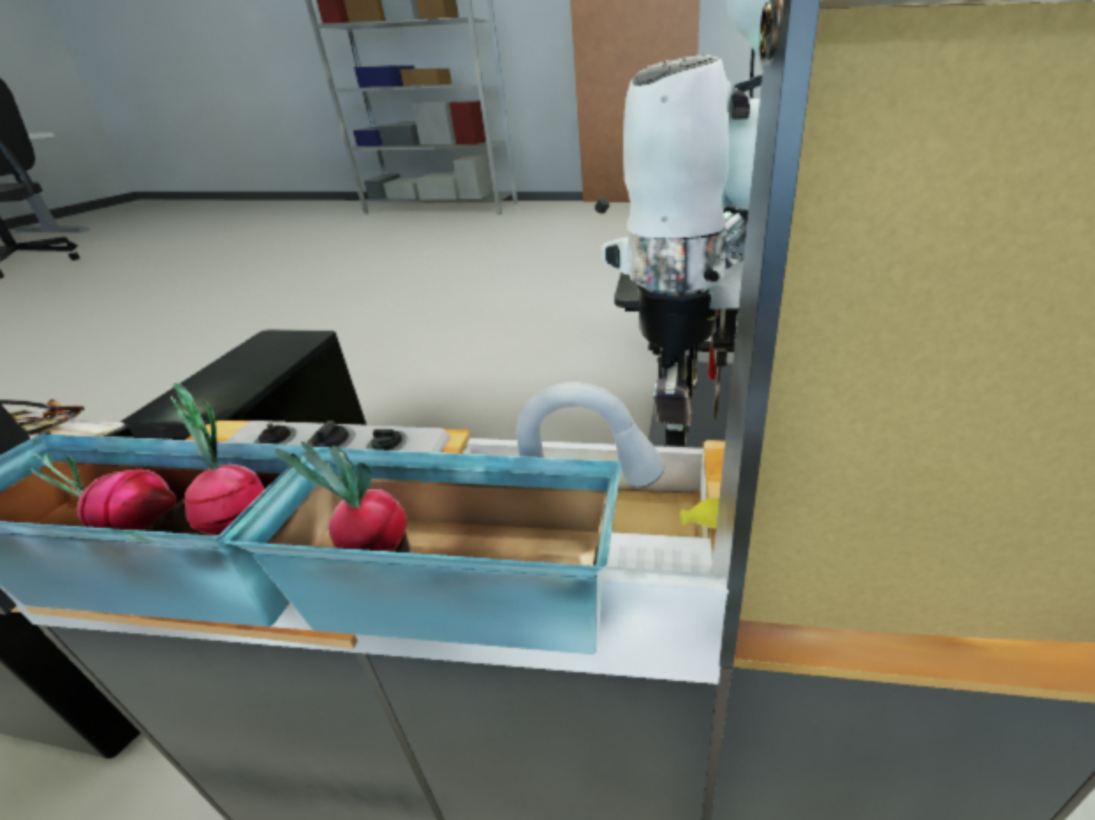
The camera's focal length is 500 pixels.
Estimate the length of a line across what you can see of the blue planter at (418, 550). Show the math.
True size ≈ 14.2 cm
Edges: (411, 638), (426, 452)
Apparent size = √((426 − 411)² + (638 − 452)²) = 187 px
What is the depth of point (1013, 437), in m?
0.322
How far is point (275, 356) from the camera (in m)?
1.181
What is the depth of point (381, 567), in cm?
34.5
